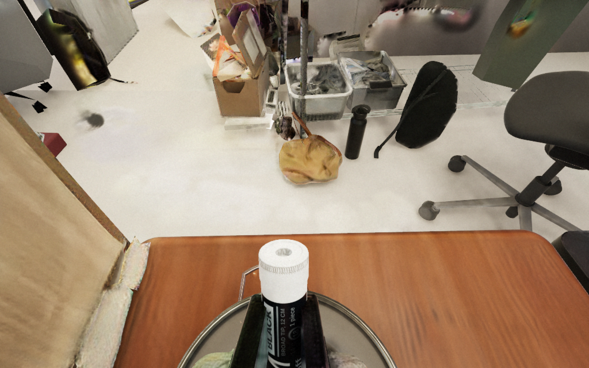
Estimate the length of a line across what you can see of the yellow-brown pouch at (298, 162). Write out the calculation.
Physical span ≈ 26.2 cm
Edges: (286, 178), (322, 136)
Apparent span = √((322 - 286)² + (178 - 136)²) = 55 px
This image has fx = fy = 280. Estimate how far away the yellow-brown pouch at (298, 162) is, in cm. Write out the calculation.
Depth = focal length · physical span / apparent span = 280 · 26.2 / 55 = 133.4 cm
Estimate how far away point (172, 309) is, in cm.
19.3
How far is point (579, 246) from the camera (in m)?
0.249
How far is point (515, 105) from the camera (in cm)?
89.3
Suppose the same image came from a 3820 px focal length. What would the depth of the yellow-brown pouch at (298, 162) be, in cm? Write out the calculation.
Depth = focal length · physical span / apparent span = 3820 · 26.2 / 55 = 1819.7 cm
